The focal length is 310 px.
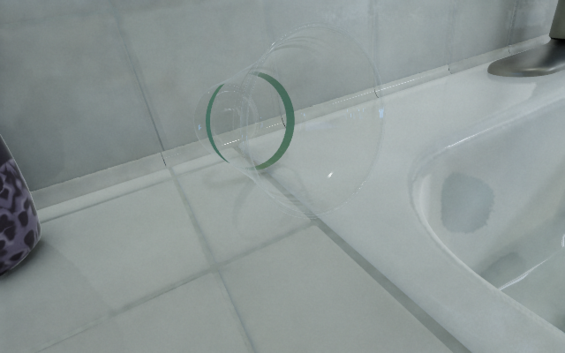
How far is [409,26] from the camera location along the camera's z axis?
0.32 meters

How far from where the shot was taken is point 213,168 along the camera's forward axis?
0.24 m

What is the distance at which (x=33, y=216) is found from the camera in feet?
0.55

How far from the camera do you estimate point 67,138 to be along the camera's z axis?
21.9 cm

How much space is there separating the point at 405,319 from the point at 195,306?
0.262 feet

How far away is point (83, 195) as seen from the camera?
230 millimetres

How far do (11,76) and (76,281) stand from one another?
0.14m

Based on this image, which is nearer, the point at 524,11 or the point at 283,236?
the point at 283,236

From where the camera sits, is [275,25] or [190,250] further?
[275,25]

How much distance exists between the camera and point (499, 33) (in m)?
0.38

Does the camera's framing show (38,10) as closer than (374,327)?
No

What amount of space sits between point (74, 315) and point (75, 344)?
1.6 centimetres

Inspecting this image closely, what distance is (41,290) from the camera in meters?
0.15

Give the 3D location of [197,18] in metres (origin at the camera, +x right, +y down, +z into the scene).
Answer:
(-0.063, -0.116, 0.228)

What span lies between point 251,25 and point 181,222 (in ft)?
0.54

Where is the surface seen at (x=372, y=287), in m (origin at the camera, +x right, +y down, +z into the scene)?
(0.035, 0.043, 0.121)

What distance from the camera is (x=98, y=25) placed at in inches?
8.01
